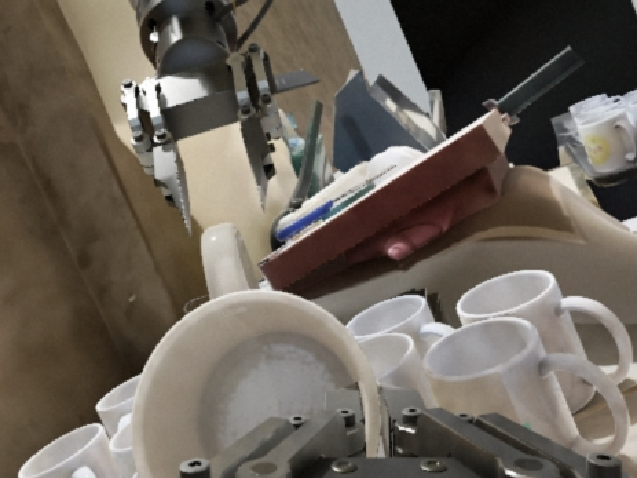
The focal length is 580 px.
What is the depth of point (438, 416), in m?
0.140
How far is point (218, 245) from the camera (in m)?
0.230
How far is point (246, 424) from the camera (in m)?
0.276
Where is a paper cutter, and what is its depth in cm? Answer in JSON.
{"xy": [383, 204], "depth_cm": 66.6}
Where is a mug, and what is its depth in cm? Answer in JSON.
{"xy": [615, 132], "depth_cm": 104.0}
